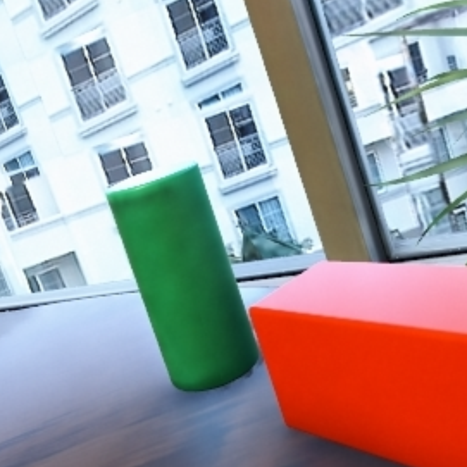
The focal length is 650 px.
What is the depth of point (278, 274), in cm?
77.4
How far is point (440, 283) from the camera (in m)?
0.129
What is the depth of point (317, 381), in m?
0.139
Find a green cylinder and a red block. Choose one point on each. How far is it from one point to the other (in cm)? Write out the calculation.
Green cylinder: pixel (180, 280), depth ≈ 17.9 cm
Red block: pixel (445, 398), depth ≈ 11.3 cm
Gap across the image ≈ 5.0 cm
Depth gap = 17.9 - 11.3 = 6.6 cm
Total distance = sqrt(gap across the image^2 + depth gap^2) = sqrt(5.0^2 + 6.6^2) = 8.3 cm
